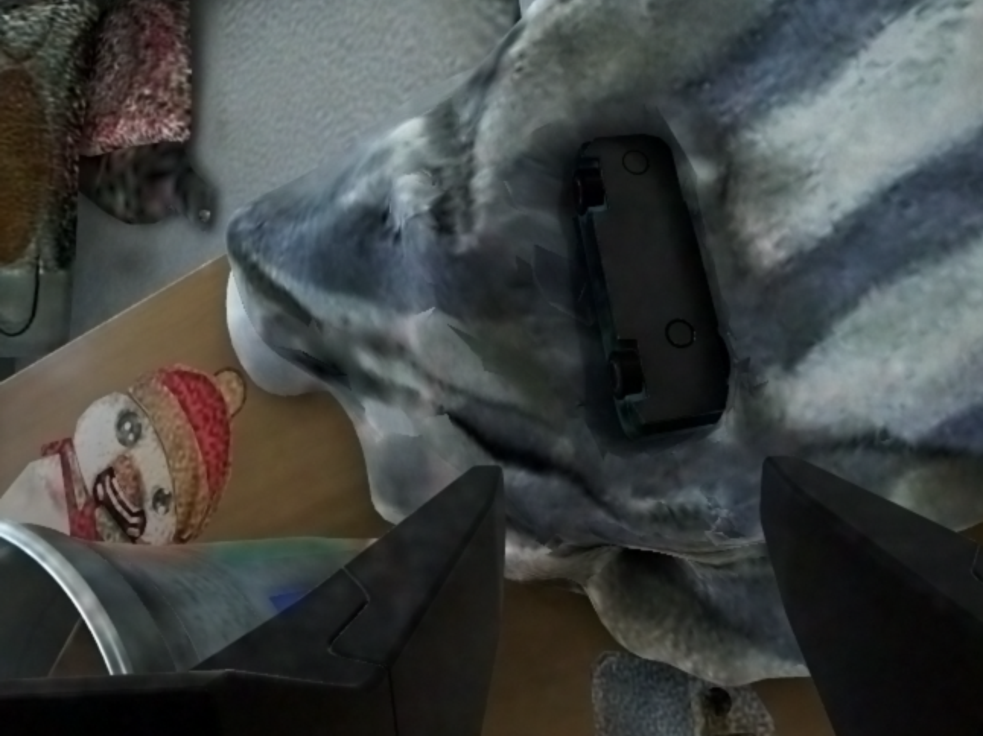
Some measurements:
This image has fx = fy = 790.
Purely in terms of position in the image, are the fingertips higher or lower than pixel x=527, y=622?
In the image, the fingertips appear higher than pixel x=527, y=622.

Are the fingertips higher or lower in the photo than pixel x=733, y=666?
In the photo, the fingertips appear higher than pixel x=733, y=666.

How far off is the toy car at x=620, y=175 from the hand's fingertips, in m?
Looks like 0.085 meters.

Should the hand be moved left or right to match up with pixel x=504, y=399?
Left for pixel x=504, y=399.

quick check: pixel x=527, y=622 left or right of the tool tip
That's left.

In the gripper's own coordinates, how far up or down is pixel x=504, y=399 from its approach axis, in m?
Shift 0.010 meters down.

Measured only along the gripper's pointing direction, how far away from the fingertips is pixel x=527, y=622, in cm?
Something like 8.7 centimeters.

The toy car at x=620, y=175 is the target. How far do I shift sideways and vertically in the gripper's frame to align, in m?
Go 0.004 meters right and 0.035 meters up.

